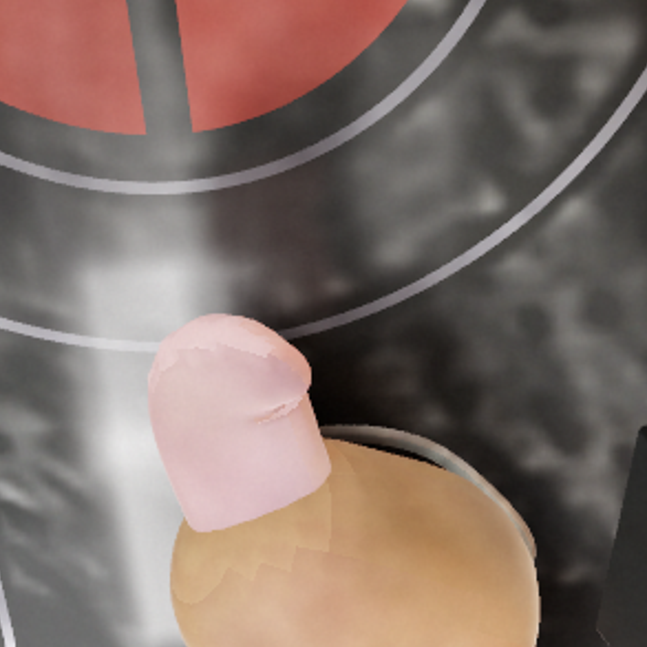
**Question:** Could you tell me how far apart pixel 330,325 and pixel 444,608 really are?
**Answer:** About 3 centimeters, straight-line.

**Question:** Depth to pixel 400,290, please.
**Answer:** I'd say 10 centimeters.

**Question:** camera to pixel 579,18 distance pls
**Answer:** The depth is 9 centimeters.

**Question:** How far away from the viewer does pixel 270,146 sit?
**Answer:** 10 centimeters.

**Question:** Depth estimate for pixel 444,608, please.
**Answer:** Approximately 9 centimeters.

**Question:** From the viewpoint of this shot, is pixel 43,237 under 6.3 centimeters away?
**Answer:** no

